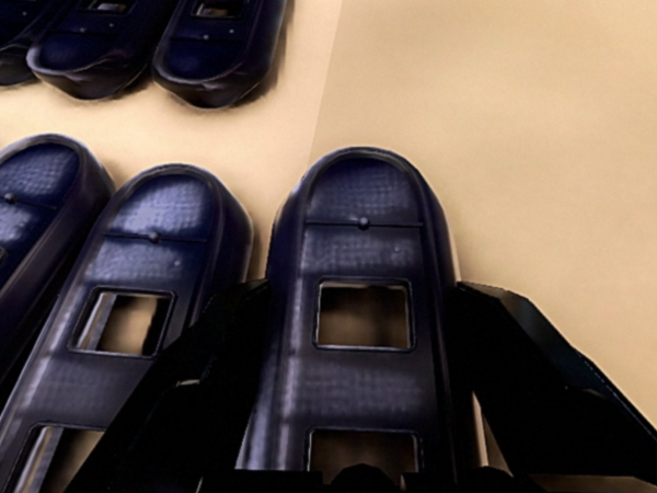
Prompt: Need depth of the spot at pixel x=337, y=80 from the camera. (Unit: inches) Return JSON.
Response: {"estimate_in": 6.8}

Prompt: How far into the scene is the spot at pixel x=212, y=456, counting from the camera? (Unit: inches) Return JSON.
Response: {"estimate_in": 2.4}

Prompt: Please report how much more distance separates the camera from the navy plastic housing at x=197, y=58 than from the spot at pixel x=646, y=319. (Unit: inches) Return JSON.
Response: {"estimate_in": 1.7}

Prompt: How much is the distance from the navy plastic housing at x=197, y=58 to the spot at pixel x=6, y=311? (Unit: inches) Return JSON.
Response: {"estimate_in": 4.9}

Prompt: camera to the spot at pixel x=6, y=311 distance pls
(Unit: inches) Return JSON.
Response: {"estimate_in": 4.1}

Prompt: From the camera, how far is the spot at pixel x=134, y=90? (Unit: inches) Return JSON.
Response: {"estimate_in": 6.8}

Prompt: Find the distance between the spot at pixel x=304, y=198 and the camera. (Unit: inches) Return JSON.
Response: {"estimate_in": 4.2}

Prompt: Find the distance between the spot at pixel x=646, y=319 and the spot at pixel x=157, y=175. (Unit: inches) Return JSON.
Response: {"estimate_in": 7.2}

